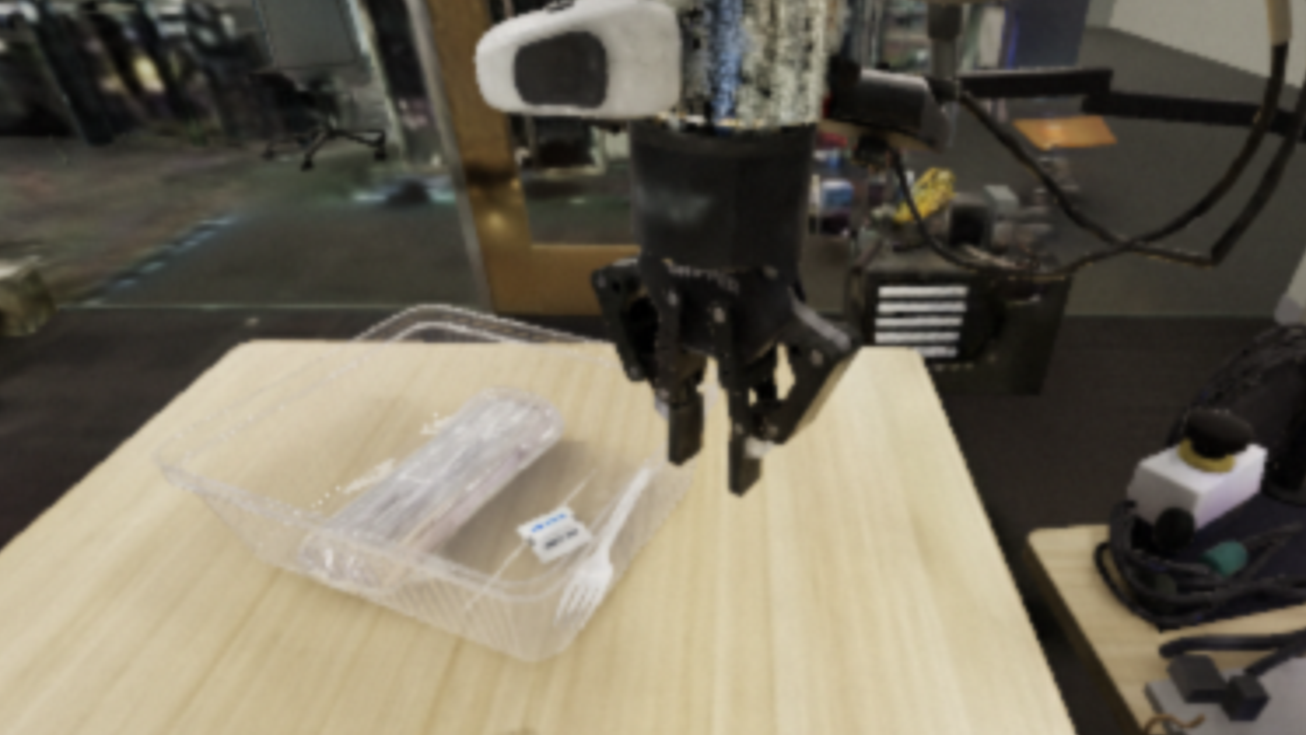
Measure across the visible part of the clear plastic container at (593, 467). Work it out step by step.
Physical span ≈ 28.8 cm
Opposite edges: (266, 388), (653, 535)
Span in the image = sqrt((653 - 266)^2 + (535 - 388)^2) = 414 px
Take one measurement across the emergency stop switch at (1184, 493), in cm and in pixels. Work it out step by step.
Physical span ≈ 12.8 cm
Opposite edges: (1140, 538), (1251, 427)
Span in the image = sqrt((1251 - 1140)^2 + (538 - 427)^2) = 157 px
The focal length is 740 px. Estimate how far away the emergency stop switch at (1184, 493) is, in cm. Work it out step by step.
Distance = focal length * physical span / span in the image = 740 * 12.8 / 157 = 60.3 cm
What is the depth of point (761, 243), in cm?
28.8
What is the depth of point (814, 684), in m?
0.43
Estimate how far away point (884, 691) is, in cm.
42.7
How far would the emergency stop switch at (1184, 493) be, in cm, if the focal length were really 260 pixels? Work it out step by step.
Distance = focal length * physical span / span in the image = 260 * 12.8 / 157 = 21.2 cm
